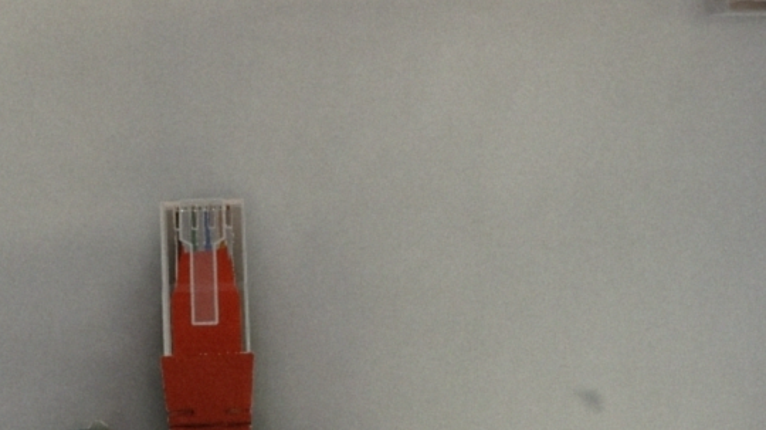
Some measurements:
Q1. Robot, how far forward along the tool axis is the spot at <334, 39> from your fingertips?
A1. 5.1 centimetres

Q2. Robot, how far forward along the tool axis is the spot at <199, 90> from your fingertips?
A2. 4.7 centimetres

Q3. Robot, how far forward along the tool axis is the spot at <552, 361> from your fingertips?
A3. 2.2 centimetres

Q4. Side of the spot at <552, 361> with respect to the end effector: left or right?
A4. Right

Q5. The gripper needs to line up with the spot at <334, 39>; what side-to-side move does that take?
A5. Right by 2.1 centimetres

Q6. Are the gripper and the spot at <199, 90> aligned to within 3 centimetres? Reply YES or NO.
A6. YES

